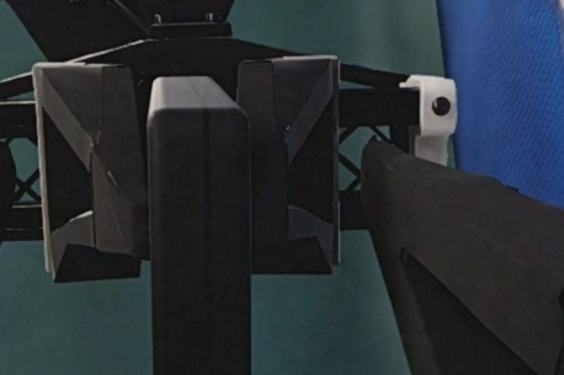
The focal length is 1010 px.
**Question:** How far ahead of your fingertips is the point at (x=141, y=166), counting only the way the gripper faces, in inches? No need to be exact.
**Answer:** About 2 in.

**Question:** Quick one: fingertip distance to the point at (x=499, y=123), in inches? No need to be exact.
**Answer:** About 15 in.

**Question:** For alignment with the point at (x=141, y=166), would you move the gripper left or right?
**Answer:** Left.

